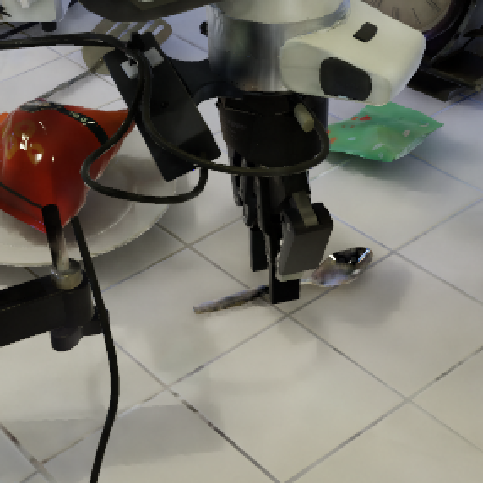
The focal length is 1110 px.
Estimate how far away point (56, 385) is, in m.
0.759
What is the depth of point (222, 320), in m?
0.802
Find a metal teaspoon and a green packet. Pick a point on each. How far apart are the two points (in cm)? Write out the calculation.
Metal teaspoon: pixel (347, 262), depth ≈ 83.3 cm
Green packet: pixel (369, 137), depth ≈ 93.3 cm
Gap in the image plane ≈ 10.9 cm
Depth gap = 93.3 - 83.3 = 10.0 cm
Total distance = sqrt(gap in the image plane^2 + depth gap^2) = sqrt(10.9^2 + 10.0^2) = 14.8 cm
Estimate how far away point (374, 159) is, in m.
0.910
